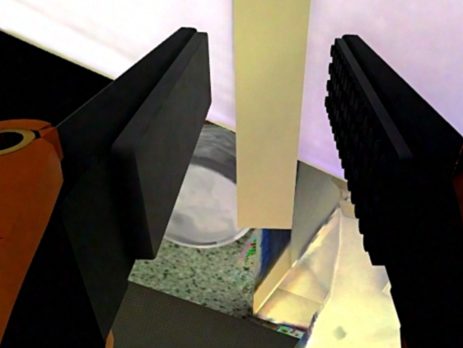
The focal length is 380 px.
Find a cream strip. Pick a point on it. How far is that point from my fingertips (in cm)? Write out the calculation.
Where the fingertips would meet: at (268, 71), depth ≈ 10.6 cm
Cream strip: at (267, 122), depth ≈ 14.5 cm
Ahead = object depth - fingertip depth = 14.5 - 10.6 = 3.9 cm
Right of the fingertips ≈ -0.2 cm
Down from the fingertips ≈ 1.0 cm
Total distance = sqrt(ahead^2 + right^2 + down^2) = sqrt(3.9^2 + (-0.2)^2 + 1.0^2) = 4.0 cm
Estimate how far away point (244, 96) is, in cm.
13.9
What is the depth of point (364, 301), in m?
0.67
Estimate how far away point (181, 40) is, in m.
0.09
